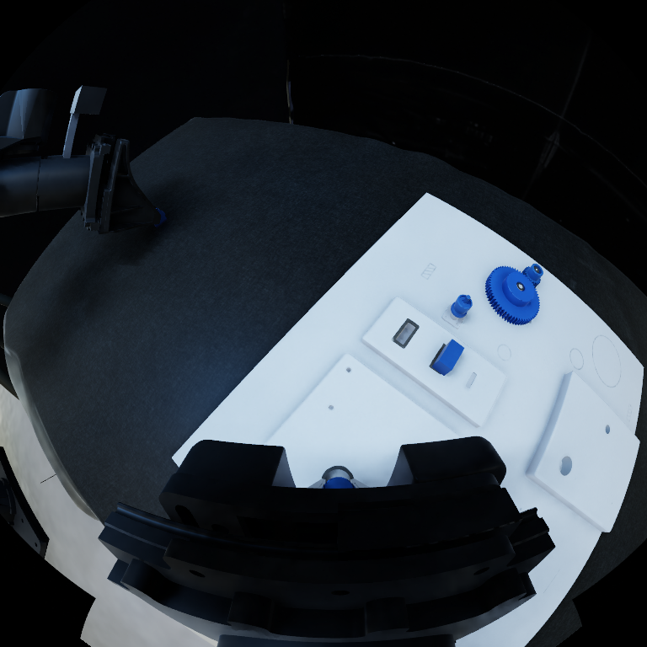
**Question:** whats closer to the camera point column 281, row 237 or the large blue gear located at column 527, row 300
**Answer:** large blue gear located at column 527, row 300

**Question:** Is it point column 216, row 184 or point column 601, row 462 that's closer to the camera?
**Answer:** point column 601, row 462

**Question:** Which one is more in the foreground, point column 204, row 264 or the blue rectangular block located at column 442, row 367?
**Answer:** blue rectangular block located at column 442, row 367

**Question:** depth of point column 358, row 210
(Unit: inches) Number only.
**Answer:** 11.5

